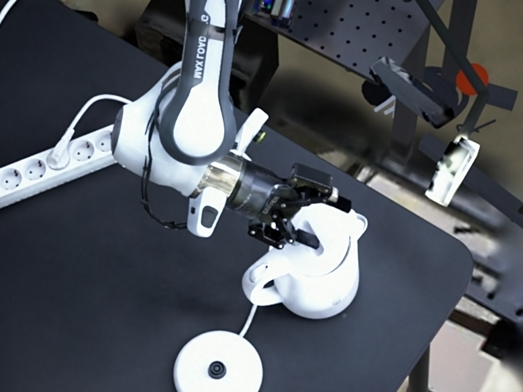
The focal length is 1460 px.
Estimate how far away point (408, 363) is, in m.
2.244
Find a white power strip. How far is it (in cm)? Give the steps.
Location: (86, 159)
Edges: (14, 163), (27, 196)
Apparent size = √((27 − 14)² + (196 − 163)²) = 35 px
Physical size ≈ 6.0 cm
Distance from the camera = focal length × physical size / apparent size = 1460 × 6.0 / 35 = 250.3 cm
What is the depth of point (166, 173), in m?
1.987
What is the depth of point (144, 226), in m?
2.352
